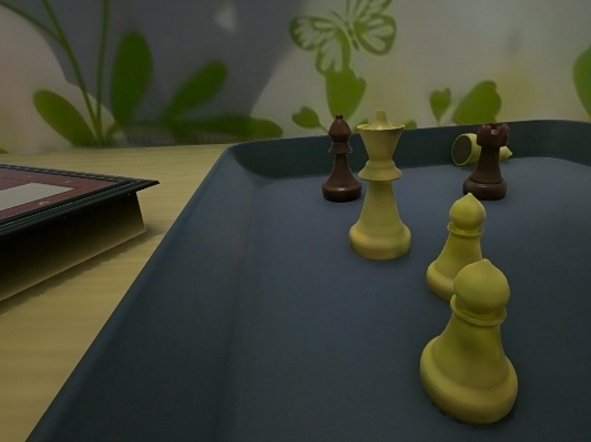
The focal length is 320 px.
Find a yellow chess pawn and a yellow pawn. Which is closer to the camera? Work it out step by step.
Yellow chess pawn: at (470, 363), depth ≈ 6.7 cm
Yellow pawn: at (468, 228), depth ≈ 9.8 cm
Depths: 6.7 < 9.8
Closer: yellow chess pawn
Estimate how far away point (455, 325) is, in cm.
6.9
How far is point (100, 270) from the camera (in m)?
0.136
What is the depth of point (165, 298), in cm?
7.7
